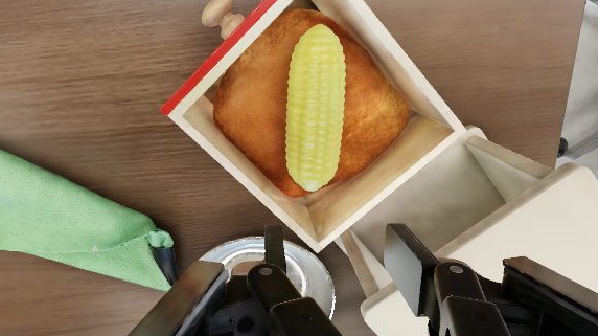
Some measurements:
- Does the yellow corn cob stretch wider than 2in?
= no
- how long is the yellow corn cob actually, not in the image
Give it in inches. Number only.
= 3.6
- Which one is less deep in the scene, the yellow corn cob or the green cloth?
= yellow corn cob
